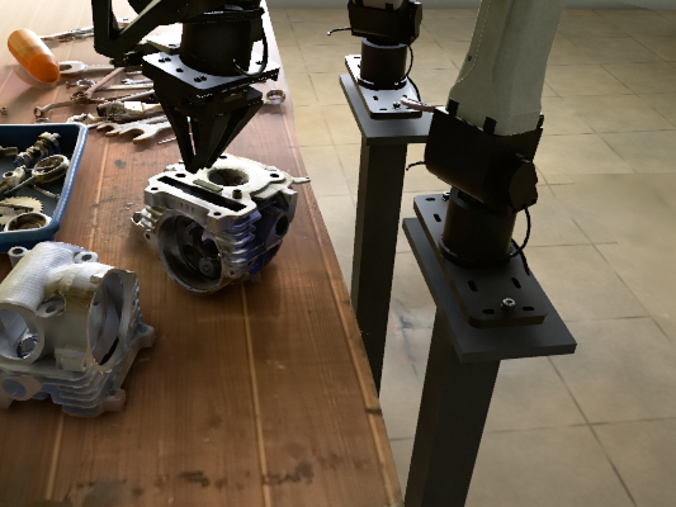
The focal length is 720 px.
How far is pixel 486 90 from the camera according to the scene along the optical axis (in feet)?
1.84

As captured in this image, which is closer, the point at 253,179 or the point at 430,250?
the point at 253,179

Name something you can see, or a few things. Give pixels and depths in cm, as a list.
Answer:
- large silver combination wrench (152,131): 92.0 cm

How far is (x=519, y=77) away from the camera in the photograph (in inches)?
21.70

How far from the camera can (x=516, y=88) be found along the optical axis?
554 millimetres

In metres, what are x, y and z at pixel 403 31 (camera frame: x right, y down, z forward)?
(0.084, -0.284, 0.924)

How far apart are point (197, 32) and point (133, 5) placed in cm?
7.7

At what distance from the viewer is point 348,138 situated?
2.36 meters

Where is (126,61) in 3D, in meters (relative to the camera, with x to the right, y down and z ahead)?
(-0.175, -0.159, 0.592)

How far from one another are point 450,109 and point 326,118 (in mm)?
1921

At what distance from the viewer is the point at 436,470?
0.84 metres

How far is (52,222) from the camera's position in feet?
2.30

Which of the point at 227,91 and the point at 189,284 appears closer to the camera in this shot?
the point at 227,91

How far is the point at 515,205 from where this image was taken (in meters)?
0.60

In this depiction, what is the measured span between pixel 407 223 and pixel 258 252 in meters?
0.20

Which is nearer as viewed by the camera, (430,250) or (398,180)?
(430,250)

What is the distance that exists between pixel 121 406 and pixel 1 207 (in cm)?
33.4

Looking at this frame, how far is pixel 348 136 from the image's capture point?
93.46 inches
